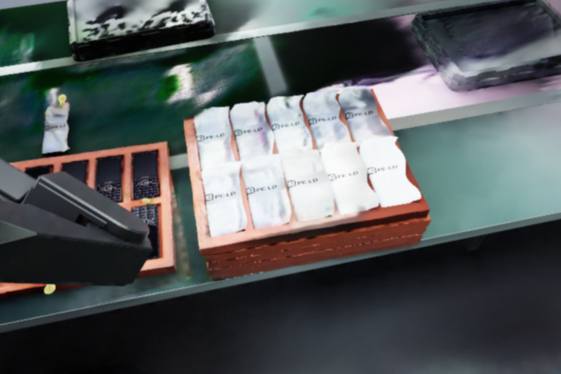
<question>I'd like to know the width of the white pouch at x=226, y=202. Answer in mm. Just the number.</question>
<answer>65</answer>
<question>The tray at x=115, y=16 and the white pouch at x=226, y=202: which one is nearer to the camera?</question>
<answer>white pouch</answer>
